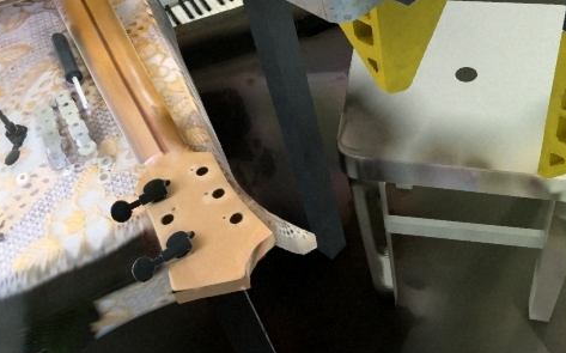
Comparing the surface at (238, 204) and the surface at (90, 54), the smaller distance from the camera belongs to the surface at (238, 204).
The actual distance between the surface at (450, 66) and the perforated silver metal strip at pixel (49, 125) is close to 0.557 metres.
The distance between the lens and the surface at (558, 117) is 0.200 metres.
